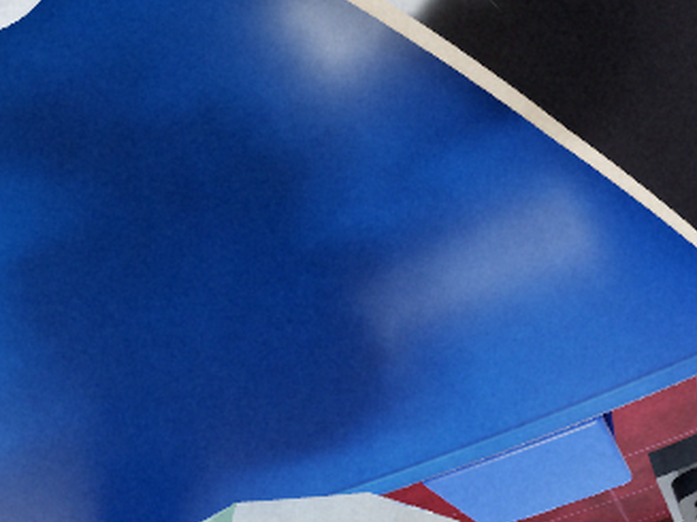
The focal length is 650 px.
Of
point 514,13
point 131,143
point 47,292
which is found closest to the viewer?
point 514,13

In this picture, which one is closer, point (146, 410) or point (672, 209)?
point (672, 209)

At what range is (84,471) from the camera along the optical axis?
19.9 centimetres

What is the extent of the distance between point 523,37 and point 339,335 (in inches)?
3.48

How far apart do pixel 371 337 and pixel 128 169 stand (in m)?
0.07

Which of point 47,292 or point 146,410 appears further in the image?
point 146,410

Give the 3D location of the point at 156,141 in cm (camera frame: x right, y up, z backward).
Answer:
(-3.4, 2.2, -11.4)

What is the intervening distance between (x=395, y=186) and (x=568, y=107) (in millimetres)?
38

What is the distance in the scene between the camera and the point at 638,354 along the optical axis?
0.579 feet

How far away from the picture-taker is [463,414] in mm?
191

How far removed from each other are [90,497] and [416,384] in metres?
0.13

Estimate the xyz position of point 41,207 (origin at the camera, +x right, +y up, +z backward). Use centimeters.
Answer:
(-6.1, 1.2, -12.0)

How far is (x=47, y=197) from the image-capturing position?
11.9 centimetres

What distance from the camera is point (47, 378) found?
0.16m

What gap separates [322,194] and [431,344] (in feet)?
0.19

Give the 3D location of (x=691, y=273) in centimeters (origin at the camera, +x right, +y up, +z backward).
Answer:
(8.8, -0.1, -15.2)

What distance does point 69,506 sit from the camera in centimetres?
21.8

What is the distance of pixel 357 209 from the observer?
0.13 metres

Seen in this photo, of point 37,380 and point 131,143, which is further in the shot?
point 37,380

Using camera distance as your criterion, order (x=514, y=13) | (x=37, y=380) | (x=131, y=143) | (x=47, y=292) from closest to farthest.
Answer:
(x=514, y=13)
(x=131, y=143)
(x=47, y=292)
(x=37, y=380)

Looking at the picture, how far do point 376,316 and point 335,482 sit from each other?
3.55 inches

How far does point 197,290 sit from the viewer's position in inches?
5.61

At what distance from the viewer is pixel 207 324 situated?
0.496 ft
